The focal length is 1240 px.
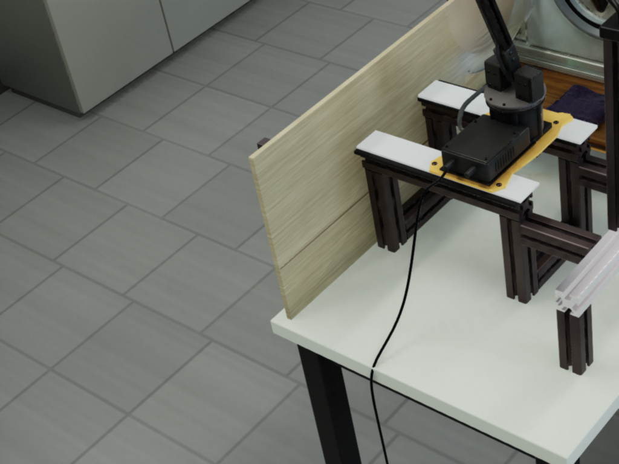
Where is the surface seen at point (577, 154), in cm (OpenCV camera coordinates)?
(43.8, -12.6, 203.2)

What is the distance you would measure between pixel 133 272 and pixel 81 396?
477 millimetres

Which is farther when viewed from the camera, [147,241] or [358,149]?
[147,241]

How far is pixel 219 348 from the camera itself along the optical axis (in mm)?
3196

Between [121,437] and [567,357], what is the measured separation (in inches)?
56.07

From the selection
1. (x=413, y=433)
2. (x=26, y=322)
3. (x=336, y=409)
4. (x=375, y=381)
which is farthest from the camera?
(x=26, y=322)

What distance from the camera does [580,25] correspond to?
87.86 inches

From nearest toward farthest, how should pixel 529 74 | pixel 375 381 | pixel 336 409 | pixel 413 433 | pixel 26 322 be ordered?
pixel 529 74 → pixel 375 381 → pixel 336 409 → pixel 413 433 → pixel 26 322

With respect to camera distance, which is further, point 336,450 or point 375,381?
point 336,450

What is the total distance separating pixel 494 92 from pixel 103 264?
5.963 feet

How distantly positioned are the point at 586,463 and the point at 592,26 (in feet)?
3.271

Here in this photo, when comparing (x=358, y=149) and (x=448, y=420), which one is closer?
(x=358, y=149)

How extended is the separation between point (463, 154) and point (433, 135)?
0.994 feet

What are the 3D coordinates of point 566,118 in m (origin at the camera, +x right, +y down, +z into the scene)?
(0.423, -0.187, 2.048)

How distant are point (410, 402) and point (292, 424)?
11.15 inches

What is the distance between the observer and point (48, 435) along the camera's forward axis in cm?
305.2

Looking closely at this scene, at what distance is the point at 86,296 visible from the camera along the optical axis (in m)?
3.456

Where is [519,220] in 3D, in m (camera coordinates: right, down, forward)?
(0.328, -0.017, 1.943)

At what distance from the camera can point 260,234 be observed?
3.546 meters

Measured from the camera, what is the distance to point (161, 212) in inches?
146.05

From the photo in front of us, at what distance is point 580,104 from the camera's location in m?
2.224

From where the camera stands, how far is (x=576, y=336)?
185.8 centimetres

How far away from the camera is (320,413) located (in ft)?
7.385
